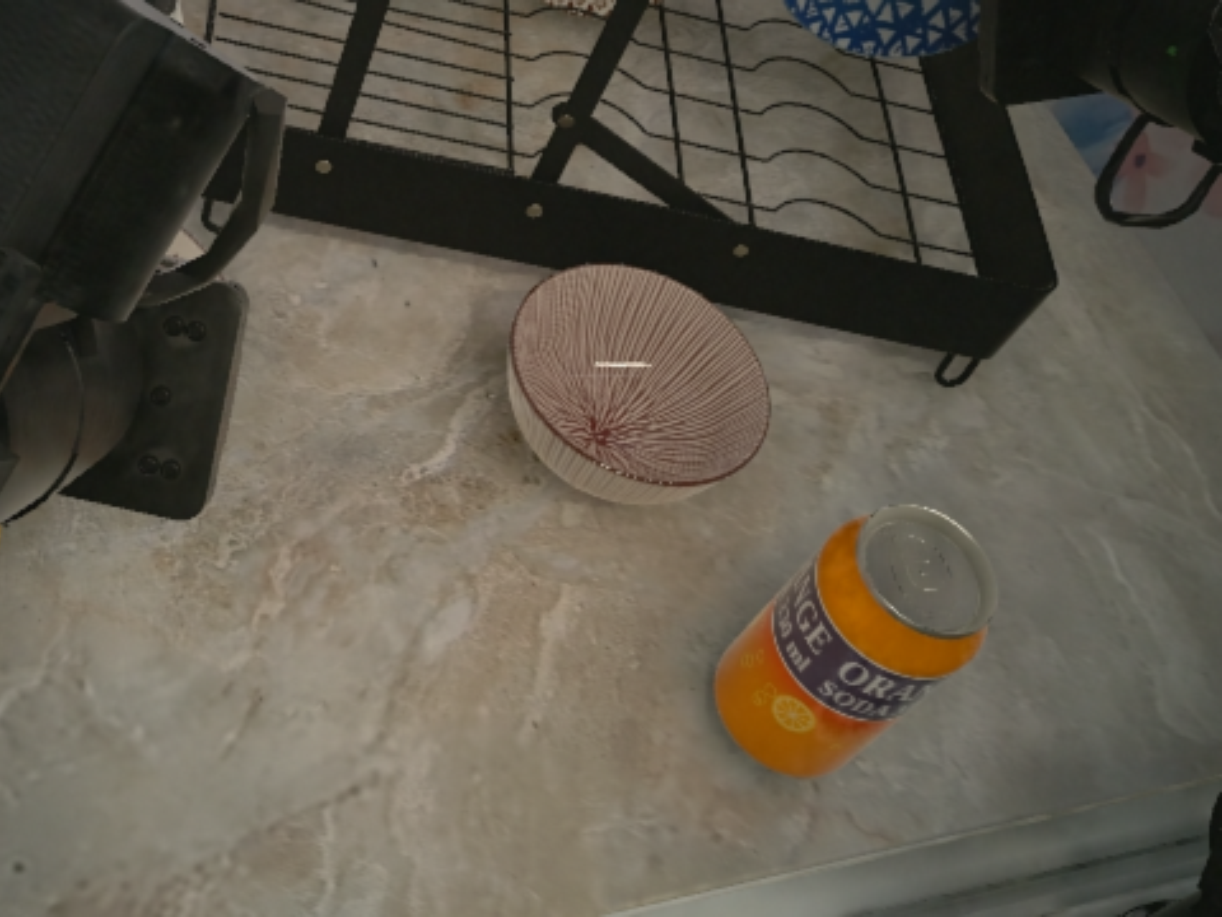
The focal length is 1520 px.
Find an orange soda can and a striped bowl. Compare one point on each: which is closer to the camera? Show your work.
Orange soda can: at (899, 564), depth ≈ 52.9 cm
Striped bowl: at (678, 378), depth ≈ 67.4 cm
Compare the depths: 52.9 < 67.4
Closer: orange soda can
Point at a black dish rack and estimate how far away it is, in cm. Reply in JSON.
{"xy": [681, 238], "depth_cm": 67.7}
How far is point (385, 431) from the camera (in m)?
0.65
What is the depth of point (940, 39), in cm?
72.6
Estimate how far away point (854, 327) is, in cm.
72.0
